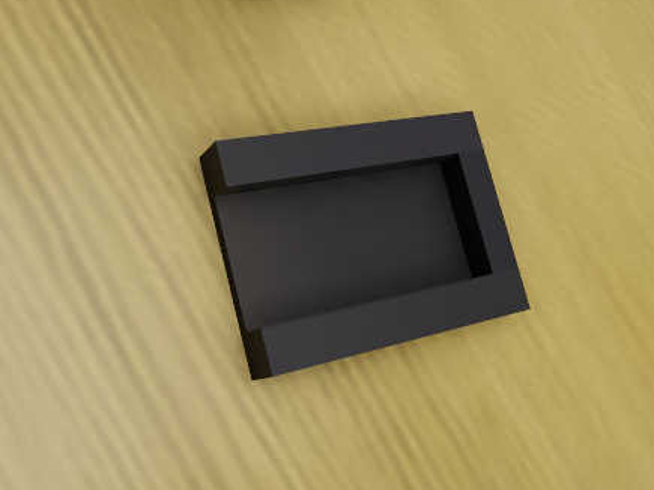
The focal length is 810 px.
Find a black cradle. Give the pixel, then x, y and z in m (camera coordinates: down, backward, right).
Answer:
(415, 262), at (0.005, -0.219, 0.024)

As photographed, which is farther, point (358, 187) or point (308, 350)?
point (358, 187)

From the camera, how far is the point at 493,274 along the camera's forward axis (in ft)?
0.717

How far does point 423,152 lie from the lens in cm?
21.7

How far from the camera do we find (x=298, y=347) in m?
0.188

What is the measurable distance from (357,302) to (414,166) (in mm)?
43

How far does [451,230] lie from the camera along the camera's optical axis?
0.227 m

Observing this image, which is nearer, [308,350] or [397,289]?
[308,350]

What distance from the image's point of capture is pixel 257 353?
0.189 metres

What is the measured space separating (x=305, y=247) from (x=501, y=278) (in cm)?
5.4

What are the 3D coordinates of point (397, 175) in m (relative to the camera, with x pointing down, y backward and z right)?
(-0.019, -0.223, 0.019)

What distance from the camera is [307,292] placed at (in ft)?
0.665

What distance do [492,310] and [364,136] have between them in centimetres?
5.7

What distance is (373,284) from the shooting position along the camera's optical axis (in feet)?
0.695

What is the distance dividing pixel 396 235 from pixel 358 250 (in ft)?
0.042

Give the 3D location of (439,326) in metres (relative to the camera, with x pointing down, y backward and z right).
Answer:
(0.021, -0.207, 0.028)

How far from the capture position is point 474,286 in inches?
8.46
